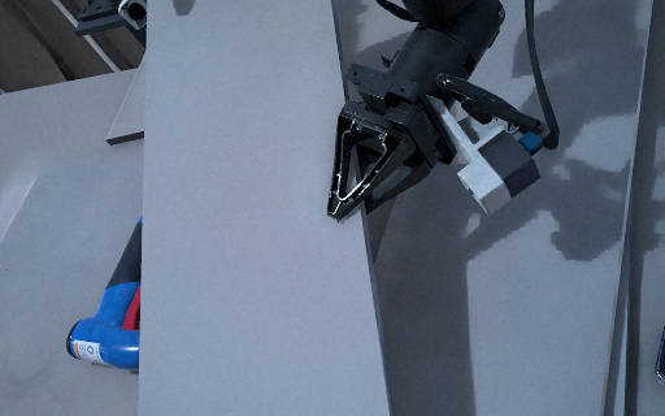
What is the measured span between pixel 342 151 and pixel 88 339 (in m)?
0.354

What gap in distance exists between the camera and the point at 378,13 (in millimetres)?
820

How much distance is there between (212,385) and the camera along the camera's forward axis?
48.7cm

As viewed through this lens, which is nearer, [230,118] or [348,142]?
[348,142]

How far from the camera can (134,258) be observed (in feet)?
2.384

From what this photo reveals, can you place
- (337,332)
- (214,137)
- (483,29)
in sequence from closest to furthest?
(337,332) → (483,29) → (214,137)

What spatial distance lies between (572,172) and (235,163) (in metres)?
0.277

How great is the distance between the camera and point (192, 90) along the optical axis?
62.1 centimetres

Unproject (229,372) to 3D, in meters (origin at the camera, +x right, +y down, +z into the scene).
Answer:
(-0.074, 0.117, 0.485)

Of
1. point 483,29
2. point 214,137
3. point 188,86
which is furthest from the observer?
point 188,86

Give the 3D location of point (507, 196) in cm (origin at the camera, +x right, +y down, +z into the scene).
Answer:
(12.0, -0.8, 46.4)

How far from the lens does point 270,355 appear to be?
0.477m

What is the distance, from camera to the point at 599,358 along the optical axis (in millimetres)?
463

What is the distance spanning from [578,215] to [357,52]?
1.187ft

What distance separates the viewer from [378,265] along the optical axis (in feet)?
1.940

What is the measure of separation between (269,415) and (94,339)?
295 mm

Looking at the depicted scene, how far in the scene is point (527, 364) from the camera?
483 millimetres

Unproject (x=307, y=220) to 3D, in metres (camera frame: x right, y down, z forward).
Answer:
(-0.019, 0.009, 0.511)

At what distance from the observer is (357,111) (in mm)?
504

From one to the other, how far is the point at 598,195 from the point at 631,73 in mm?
128

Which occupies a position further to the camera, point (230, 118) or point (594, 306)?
point (230, 118)

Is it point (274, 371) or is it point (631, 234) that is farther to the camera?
point (631, 234)

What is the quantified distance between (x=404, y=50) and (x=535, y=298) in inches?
8.33
